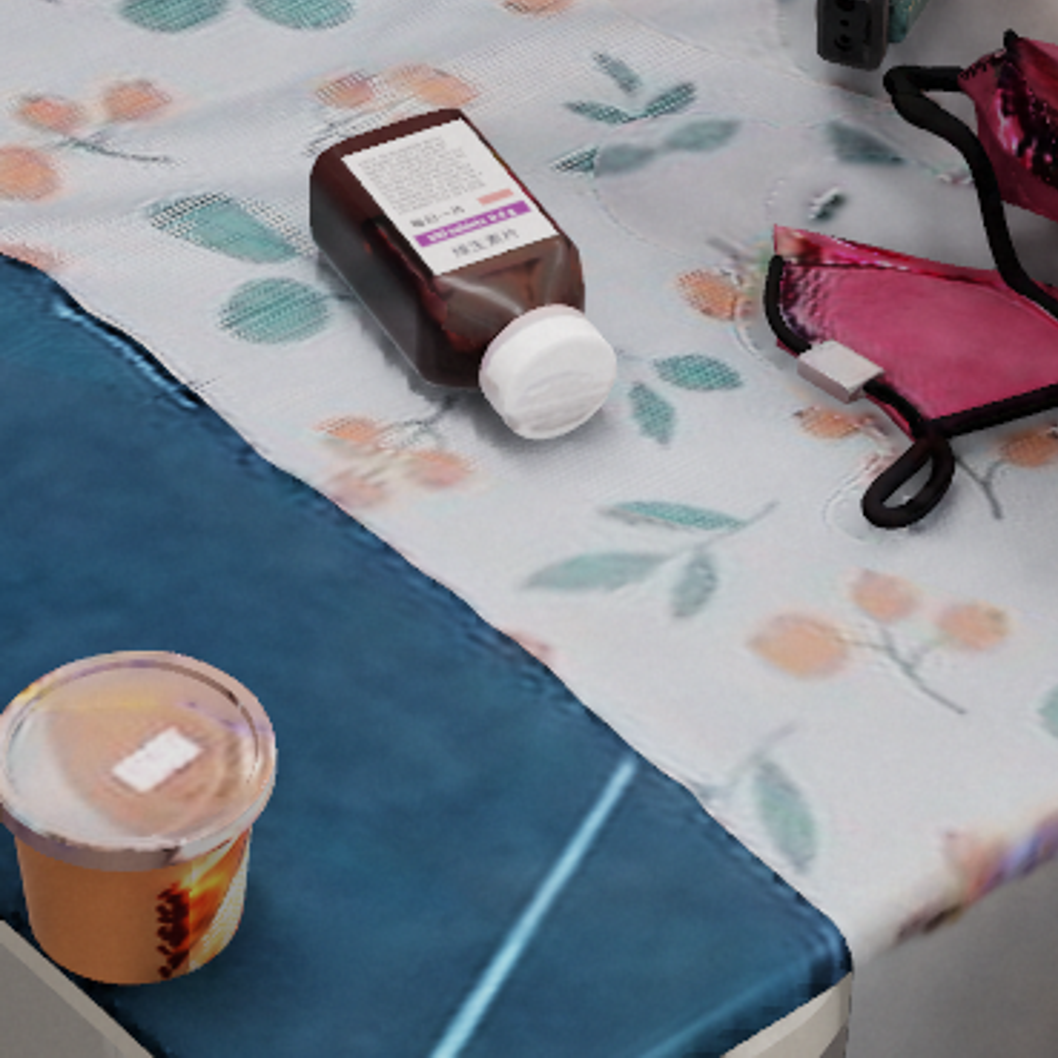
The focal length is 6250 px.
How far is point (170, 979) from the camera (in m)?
1.69
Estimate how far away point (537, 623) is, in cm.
180.7
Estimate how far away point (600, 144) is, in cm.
198.3
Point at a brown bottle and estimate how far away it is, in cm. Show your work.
Pixel: (445, 302)
Endpoints: (364, 303), (519, 180)
Apparent span = √((519 − 364)² + (303 − 180)²) = 198 px
True span ≈ 6.0 cm
Depth = focal length × true span ÷ apparent span = 6250 × 6.0 ÷ 198 = 189.4 cm
